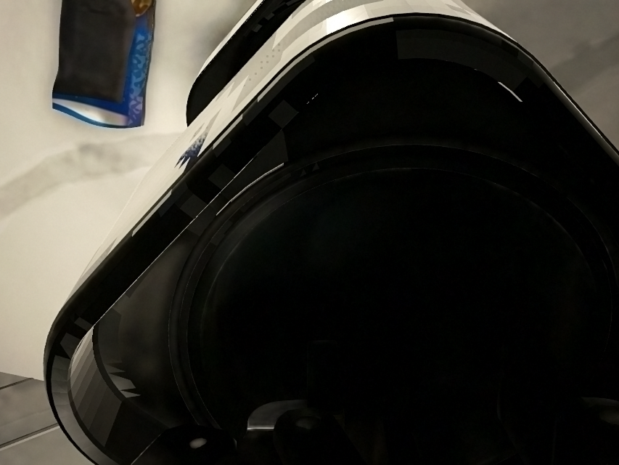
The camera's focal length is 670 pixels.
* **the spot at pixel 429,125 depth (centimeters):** 14.7
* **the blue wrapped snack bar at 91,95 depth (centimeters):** 37.1
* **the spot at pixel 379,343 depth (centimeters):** 23.2
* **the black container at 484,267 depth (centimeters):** 21.8
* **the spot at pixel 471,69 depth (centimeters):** 14.1
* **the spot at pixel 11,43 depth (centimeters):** 36.7
